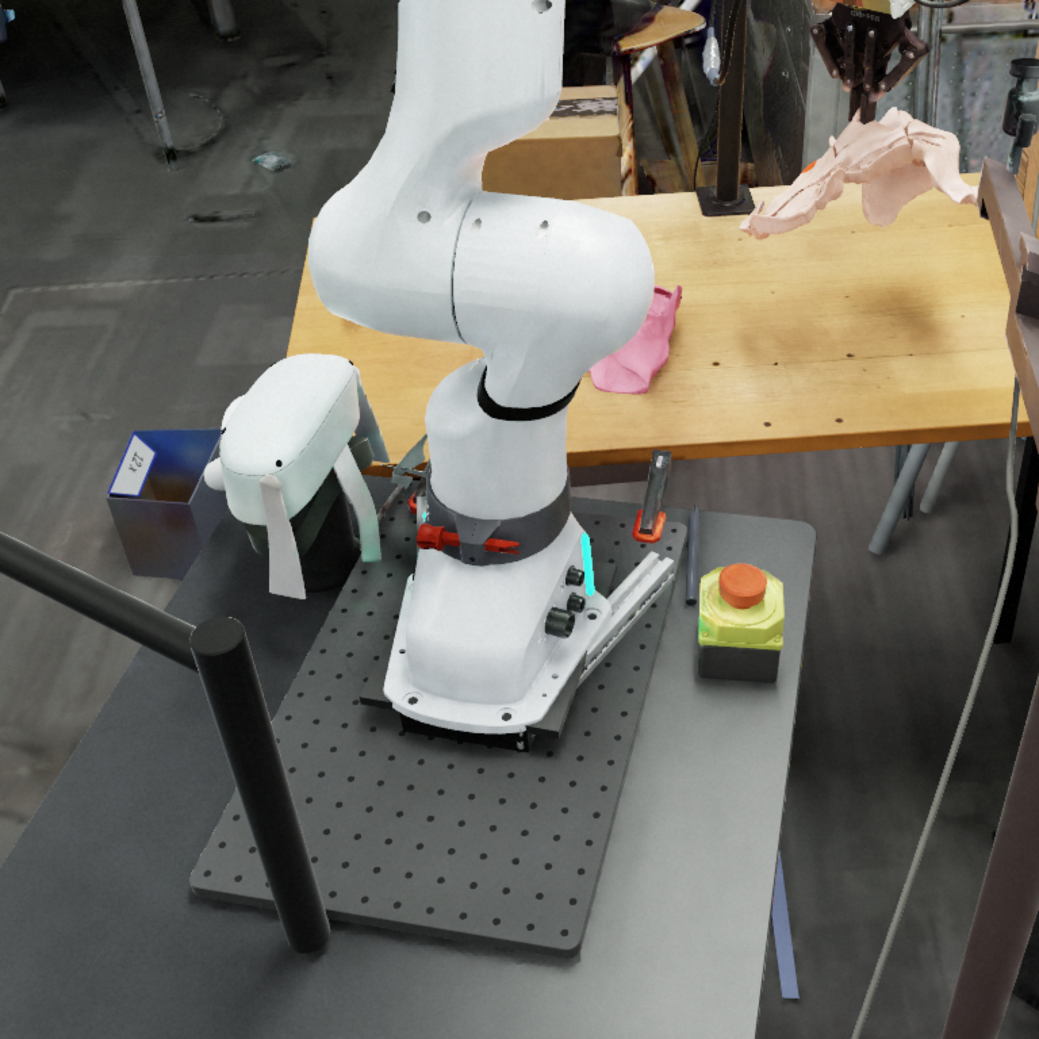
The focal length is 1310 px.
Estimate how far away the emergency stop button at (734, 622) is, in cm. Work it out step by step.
Physical size: about 7.0 cm
Opposite edges: (699, 622), (782, 624)
Apparent size = sqrt((782 - 699)^2 + (624 - 622)^2) = 83 px
Distance = focal length * physical size / apparent size = 1310 * 7.0 / 83 = 110.5 cm
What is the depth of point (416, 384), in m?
1.54
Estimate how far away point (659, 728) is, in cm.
110.6
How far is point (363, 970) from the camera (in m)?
0.95
